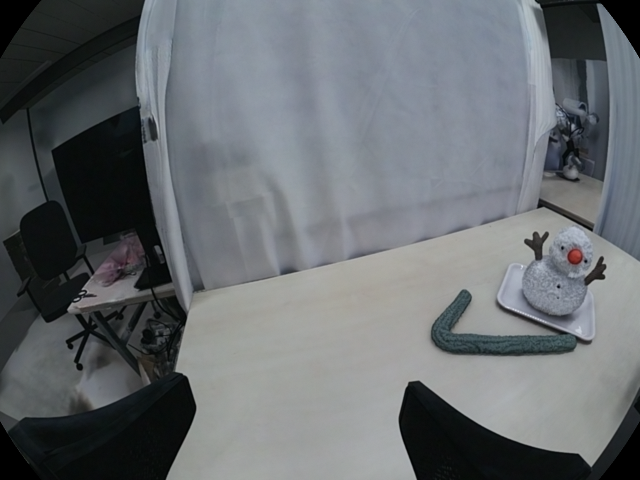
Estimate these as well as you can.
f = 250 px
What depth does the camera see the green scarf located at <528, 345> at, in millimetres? 316 millimetres
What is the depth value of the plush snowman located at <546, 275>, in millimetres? 356 millimetres
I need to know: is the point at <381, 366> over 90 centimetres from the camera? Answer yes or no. no
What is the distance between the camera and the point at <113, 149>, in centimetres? 52.7 centimetres
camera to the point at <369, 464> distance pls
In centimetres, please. 23.6 centimetres
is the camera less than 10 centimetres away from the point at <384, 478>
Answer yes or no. no
